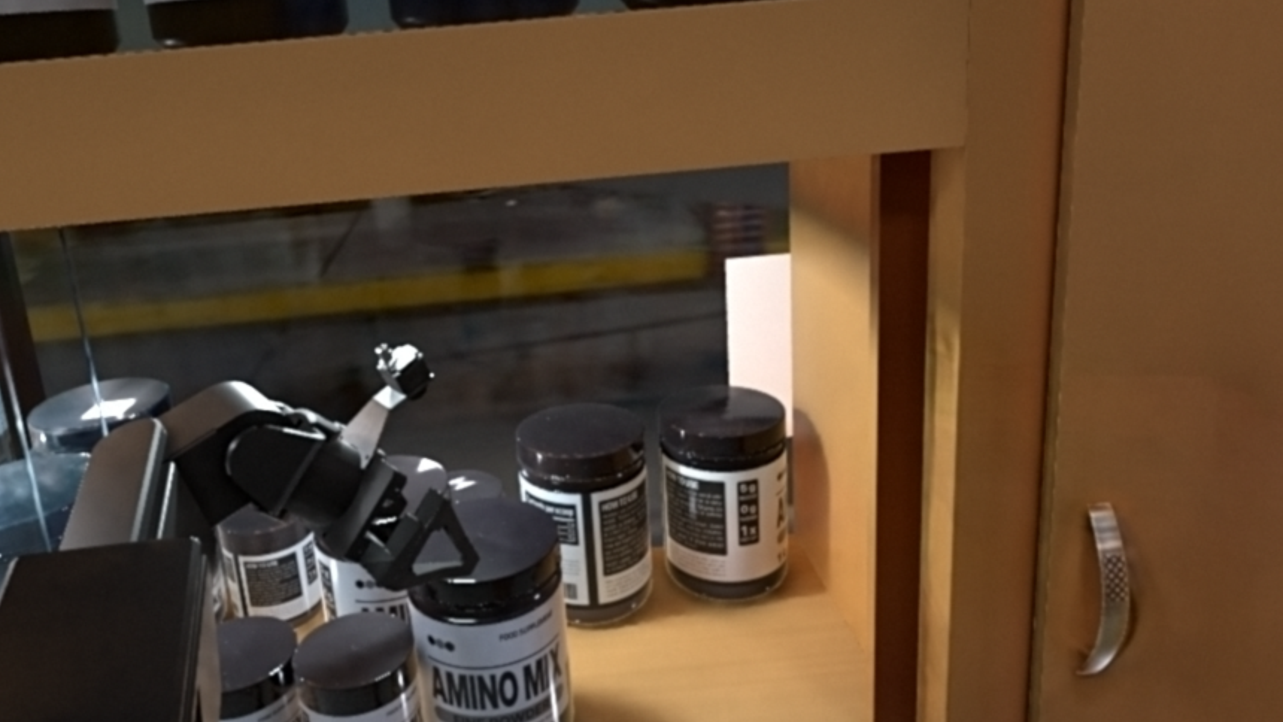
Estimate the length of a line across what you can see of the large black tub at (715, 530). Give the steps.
Actual span ≈ 12.1 cm
Edges: (662, 516), (787, 514)
Span in the image = √((787 - 662)² + (516 - 514)²) = 125 px
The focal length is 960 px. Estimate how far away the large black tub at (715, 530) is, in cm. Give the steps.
Depth = focal length · actual span / span in the image = 960 · 12.1 / 125 = 92.9 cm
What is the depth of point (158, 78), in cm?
55.0
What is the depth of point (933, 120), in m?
0.578
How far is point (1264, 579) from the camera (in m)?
0.651
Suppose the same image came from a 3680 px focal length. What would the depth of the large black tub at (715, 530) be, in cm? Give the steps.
Depth = focal length · actual span / span in the image = 3680 · 12.1 / 125 = 356.2 cm
